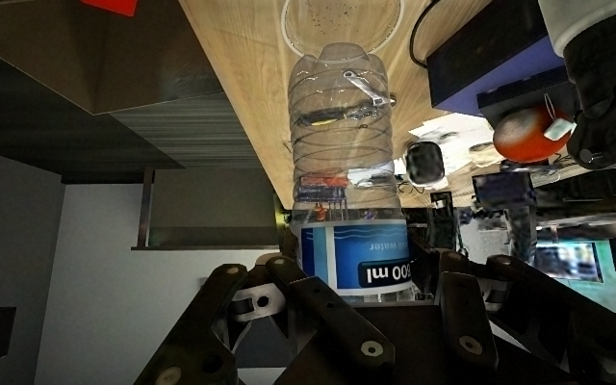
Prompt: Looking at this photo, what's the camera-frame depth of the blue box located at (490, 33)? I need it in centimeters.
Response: 33.3 cm

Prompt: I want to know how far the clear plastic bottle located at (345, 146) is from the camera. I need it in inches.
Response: 5.6 in

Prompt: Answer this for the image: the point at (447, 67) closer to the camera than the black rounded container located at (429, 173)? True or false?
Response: true

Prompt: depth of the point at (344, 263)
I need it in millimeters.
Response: 131 mm

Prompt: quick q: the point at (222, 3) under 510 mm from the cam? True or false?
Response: true

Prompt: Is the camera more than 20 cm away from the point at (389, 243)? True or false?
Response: false

